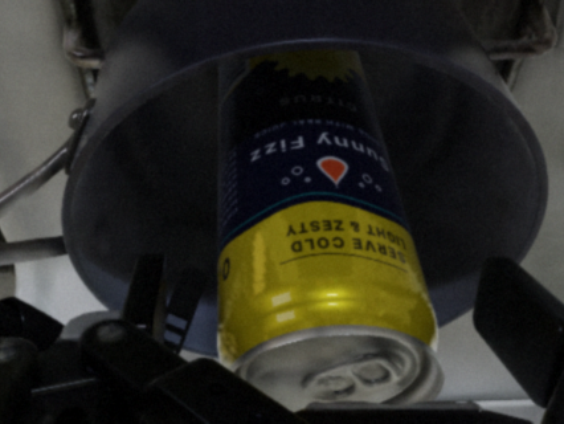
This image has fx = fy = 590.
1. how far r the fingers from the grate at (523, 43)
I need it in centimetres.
15.2 centimeters
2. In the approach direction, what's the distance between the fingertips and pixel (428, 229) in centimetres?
9.3 centimeters
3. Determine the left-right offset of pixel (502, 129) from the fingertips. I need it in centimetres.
Right by 7.7 centimeters
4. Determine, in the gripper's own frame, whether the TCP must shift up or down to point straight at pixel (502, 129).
Up
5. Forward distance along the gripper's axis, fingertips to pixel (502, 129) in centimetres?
5.2 centimeters
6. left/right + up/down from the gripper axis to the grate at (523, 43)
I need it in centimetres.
Right by 10.3 centimeters and up by 5.5 centimeters
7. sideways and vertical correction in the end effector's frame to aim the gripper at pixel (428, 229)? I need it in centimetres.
Right by 7.1 centimeters and down by 2.8 centimeters
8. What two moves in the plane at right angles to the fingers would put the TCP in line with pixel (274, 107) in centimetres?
Left by 1.0 centimeters and up by 4.2 centimeters
